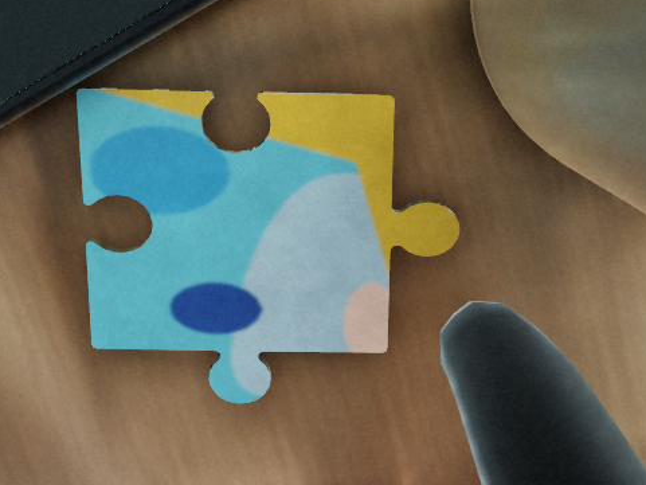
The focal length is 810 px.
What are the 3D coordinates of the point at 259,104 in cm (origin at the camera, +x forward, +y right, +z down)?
(15.1, -1.2, -2.6)

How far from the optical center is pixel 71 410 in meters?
0.164

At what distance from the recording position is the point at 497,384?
72 mm

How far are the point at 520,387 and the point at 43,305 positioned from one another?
0.115m

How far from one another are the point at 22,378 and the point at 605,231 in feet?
0.390

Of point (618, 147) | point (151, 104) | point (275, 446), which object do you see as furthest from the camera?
point (275, 446)

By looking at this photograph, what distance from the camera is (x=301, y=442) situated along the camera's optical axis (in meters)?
0.168

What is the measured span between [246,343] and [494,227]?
53mm

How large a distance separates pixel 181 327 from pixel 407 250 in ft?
0.151

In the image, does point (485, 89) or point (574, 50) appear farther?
point (485, 89)

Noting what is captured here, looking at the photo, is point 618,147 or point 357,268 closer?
point 618,147

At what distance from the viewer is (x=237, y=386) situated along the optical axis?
161 millimetres

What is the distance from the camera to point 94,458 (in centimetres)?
16.7

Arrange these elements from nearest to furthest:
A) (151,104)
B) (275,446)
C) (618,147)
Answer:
(618,147)
(151,104)
(275,446)

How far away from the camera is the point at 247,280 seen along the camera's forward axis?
156 millimetres

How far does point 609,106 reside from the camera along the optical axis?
3.30 inches

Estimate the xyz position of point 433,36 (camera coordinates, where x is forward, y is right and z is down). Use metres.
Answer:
(0.150, 0.020, -0.038)

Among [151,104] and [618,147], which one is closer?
[618,147]

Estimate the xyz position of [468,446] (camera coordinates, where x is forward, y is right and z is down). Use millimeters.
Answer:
(170, 30, 42)

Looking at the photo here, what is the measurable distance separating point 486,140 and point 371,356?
48 mm

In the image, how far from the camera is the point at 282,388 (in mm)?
165

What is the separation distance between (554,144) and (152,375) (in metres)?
0.089

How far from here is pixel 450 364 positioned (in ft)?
0.276
